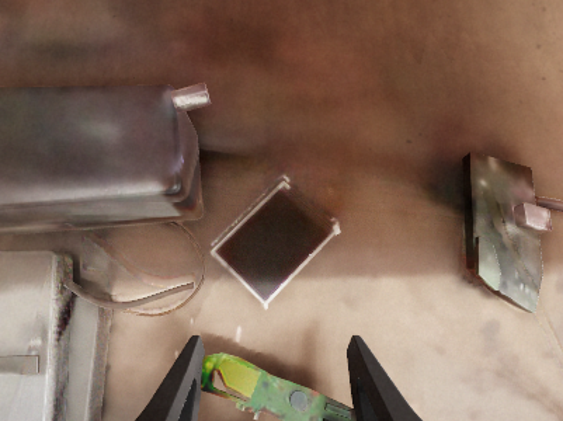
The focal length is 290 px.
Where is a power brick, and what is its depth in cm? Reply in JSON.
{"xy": [132, 132], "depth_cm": 12.9}
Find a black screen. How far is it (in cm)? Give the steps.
Location: (275, 240)
Opposite edges: (238, 280), (312, 206)
Size in the image = √((312 − 238)² + (280 − 206)²) = 105 px
Physical size ≈ 5.8 cm
Depth = focal length × physical size ÷ size in the image = 290 × 5.8 ÷ 105 = 16.0 cm
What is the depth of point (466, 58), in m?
0.181
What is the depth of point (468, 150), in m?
0.168
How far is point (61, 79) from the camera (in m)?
0.187
